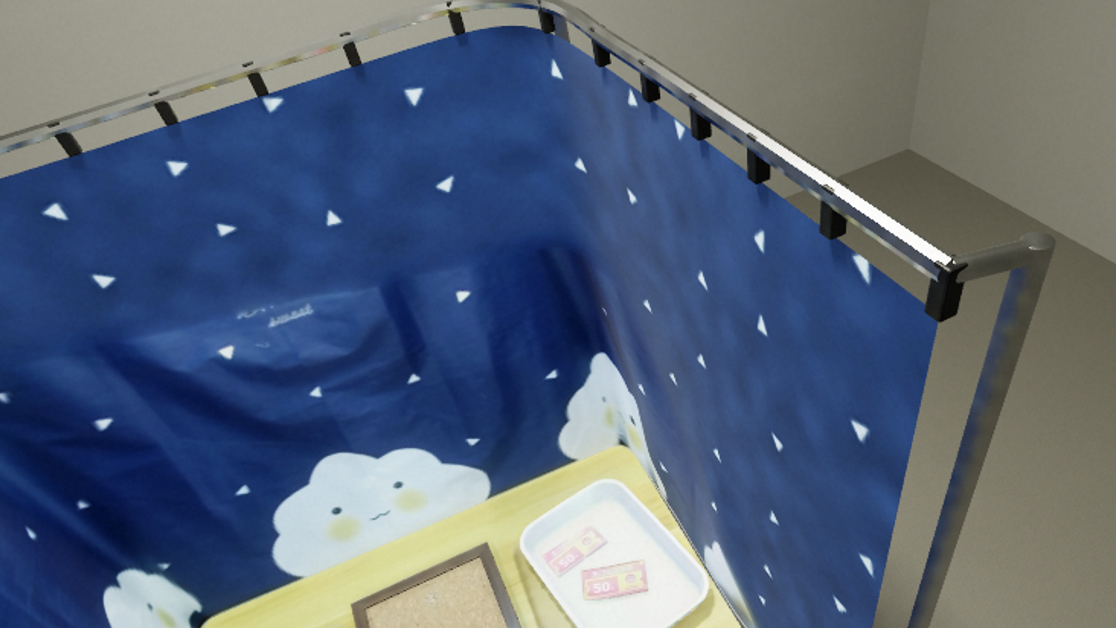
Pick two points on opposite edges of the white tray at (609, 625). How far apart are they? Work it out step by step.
Physical size ≈ 25.7 cm
Edge pixels: (560, 605), (665, 527)
Size in the image = √((665 − 560)² + (605 − 527)²) = 131 px
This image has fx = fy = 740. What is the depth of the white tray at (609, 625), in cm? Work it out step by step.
Depth = focal length × physical size ÷ size in the image = 740 × 25.7 ÷ 131 = 145.2 cm
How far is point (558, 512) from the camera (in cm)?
156.3
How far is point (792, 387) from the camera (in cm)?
78.6
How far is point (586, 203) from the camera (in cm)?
119.0
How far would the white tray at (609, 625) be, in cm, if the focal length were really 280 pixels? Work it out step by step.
Depth = focal length × physical size ÷ size in the image = 280 × 25.7 ÷ 131 = 54.9 cm
